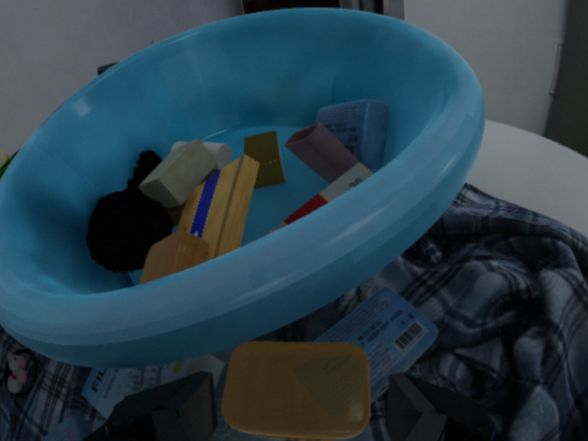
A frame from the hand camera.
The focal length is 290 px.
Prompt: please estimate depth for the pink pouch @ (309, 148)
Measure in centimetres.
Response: 17.8 centimetres

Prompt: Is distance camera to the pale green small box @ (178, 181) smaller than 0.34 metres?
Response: Yes

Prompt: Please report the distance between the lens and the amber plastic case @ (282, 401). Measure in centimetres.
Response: 10.3 centimetres

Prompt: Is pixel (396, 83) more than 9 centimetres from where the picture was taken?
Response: Yes

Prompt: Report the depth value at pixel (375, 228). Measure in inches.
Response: 2.4 inches

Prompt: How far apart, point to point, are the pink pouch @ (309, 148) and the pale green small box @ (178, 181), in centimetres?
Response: 9.3 centimetres

